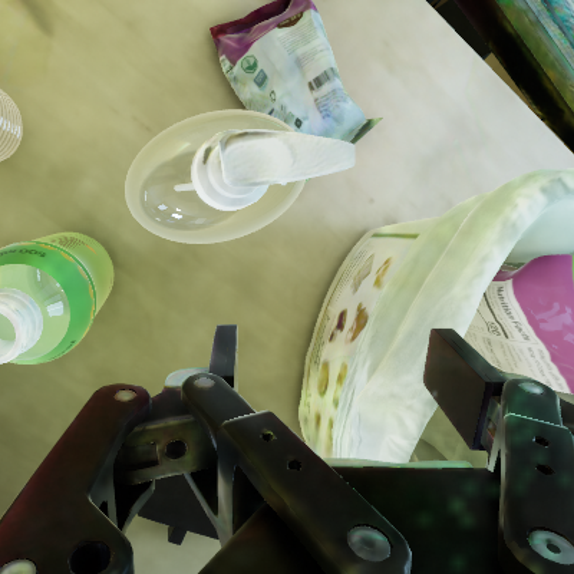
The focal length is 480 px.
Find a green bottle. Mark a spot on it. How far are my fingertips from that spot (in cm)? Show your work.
Where the fingertips would meet: pixel (327, 346), depth ≈ 16.9 cm
Green bottle: pixel (23, 319), depth ≈ 20.2 cm
Forward = object depth − fingertip depth = 20.2 − 16.9 = 3.3 cm
Right of the fingertips ≈ -12.2 cm
Down from the fingertips ≈ -0.7 cm
Distance = √(forward² + right² + down²) = √(3.3² + (-12.2)² + (-0.7)²) = 12.7 cm
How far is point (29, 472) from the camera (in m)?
0.417
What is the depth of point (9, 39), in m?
0.365
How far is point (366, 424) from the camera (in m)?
0.247
